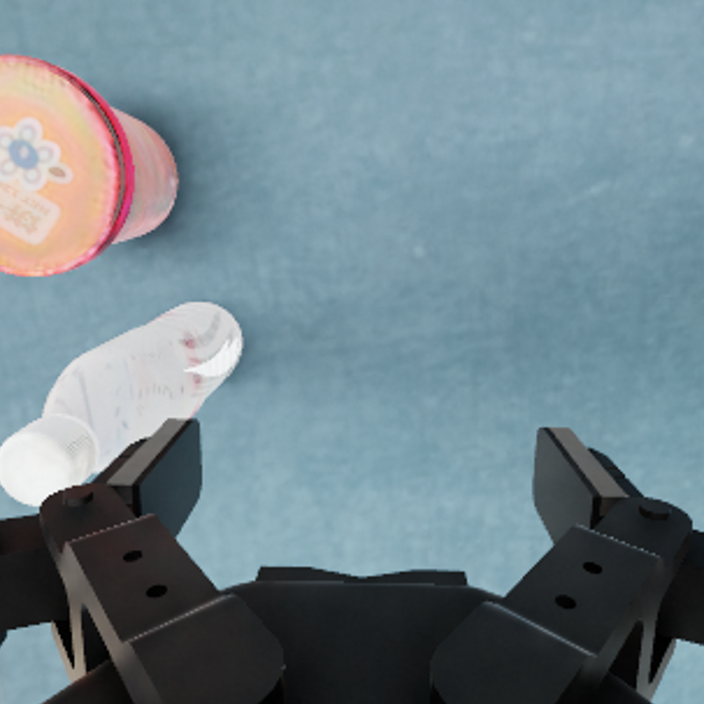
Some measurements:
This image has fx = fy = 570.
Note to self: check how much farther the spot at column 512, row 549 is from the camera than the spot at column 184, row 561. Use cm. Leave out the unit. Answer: 39.7
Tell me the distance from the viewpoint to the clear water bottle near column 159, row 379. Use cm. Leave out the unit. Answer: 29.1
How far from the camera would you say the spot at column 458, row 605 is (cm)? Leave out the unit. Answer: 8.0
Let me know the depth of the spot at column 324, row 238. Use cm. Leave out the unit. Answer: 41.7
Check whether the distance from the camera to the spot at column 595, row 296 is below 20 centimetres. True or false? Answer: False.
